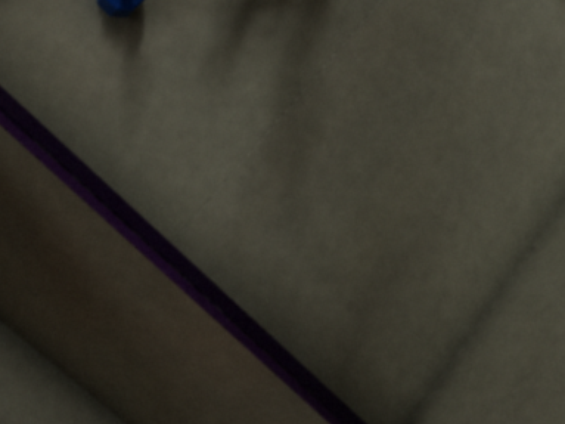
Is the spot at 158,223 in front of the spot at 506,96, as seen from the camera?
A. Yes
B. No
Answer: A. Yes
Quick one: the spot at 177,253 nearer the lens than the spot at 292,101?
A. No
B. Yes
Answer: B. Yes
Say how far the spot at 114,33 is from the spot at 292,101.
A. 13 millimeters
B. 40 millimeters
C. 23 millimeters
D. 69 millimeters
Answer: D. 69 millimeters
